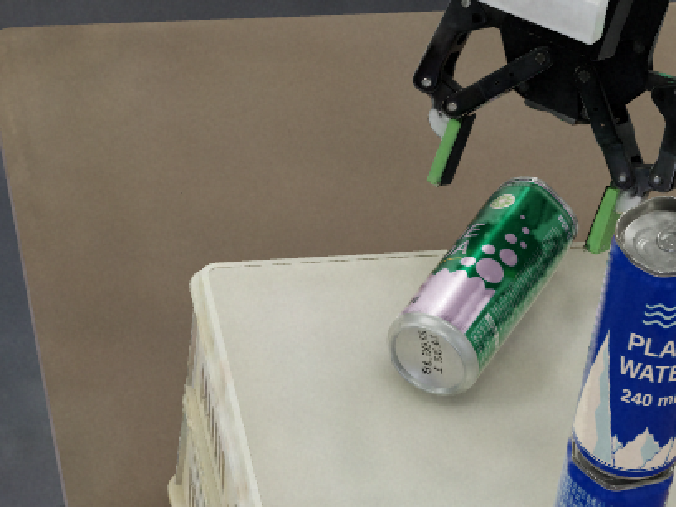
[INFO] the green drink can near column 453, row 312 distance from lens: 1.9m
